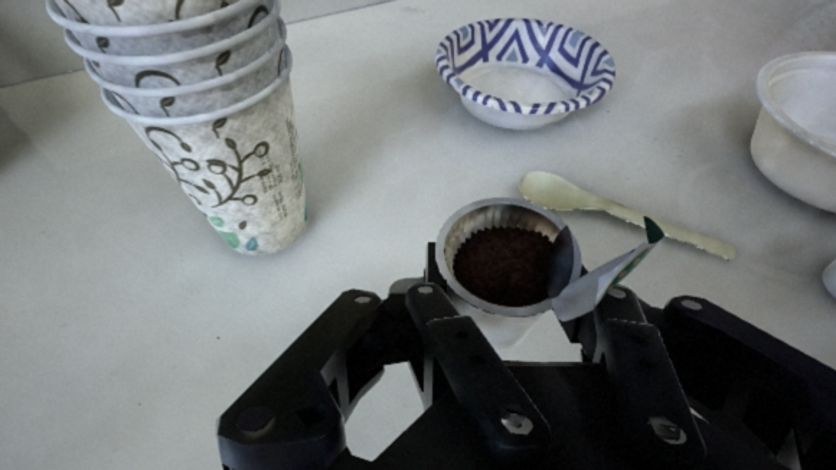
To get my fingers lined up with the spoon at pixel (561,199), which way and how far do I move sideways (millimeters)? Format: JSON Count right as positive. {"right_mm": 73}
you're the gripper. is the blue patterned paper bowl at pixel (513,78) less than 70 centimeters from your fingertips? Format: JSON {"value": true}
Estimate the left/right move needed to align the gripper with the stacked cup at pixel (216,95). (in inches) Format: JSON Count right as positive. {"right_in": -4.6}
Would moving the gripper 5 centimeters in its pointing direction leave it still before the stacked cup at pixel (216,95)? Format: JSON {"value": false}
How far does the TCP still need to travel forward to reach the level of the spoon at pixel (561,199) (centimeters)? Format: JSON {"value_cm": 13.8}
